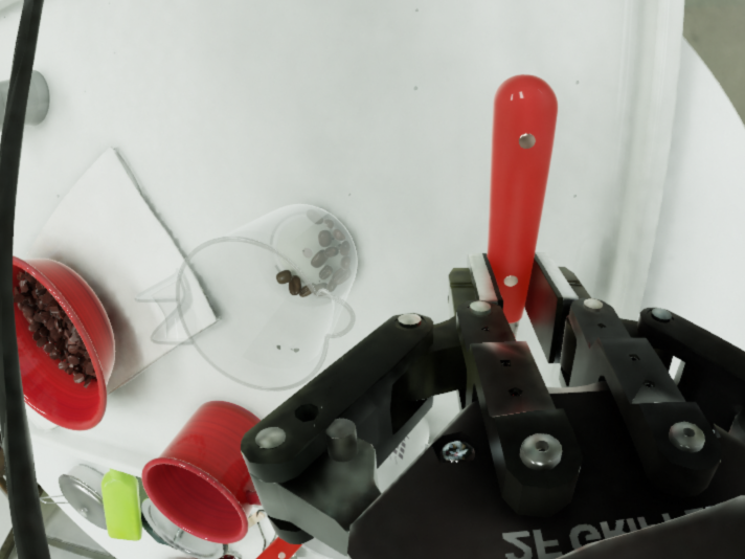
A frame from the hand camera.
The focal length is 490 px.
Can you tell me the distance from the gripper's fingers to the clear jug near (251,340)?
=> approx. 0.157 m
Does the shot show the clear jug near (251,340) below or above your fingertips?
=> below
